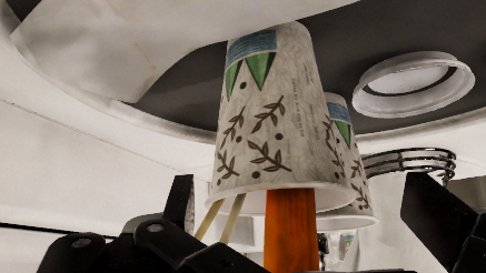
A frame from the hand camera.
Am I supposed to move up or down in my camera frame to point at the white lid at (432, 69)?
=> up
Which way and how far, horizontally and vertically, to line the fingers up with the pale stick at (200, 229) in cm? Leave out the unit. Count right and down as positive.
=> [-4.4, 4.3]
Am I to the right of the white lid at (432, 69), meaning I should slide left? (yes/no)
=> no
How far must the end effector travel sideways and vertically to aim directly at the wooden stick at (239, 199) in cm? Leave out the unit. Use signs: + is right and down.
=> [-2.2, 2.6]
Check the distance from my fingertips to the spot at (152, 195). I need it in cm. Leave out the unit.
=> 42.7
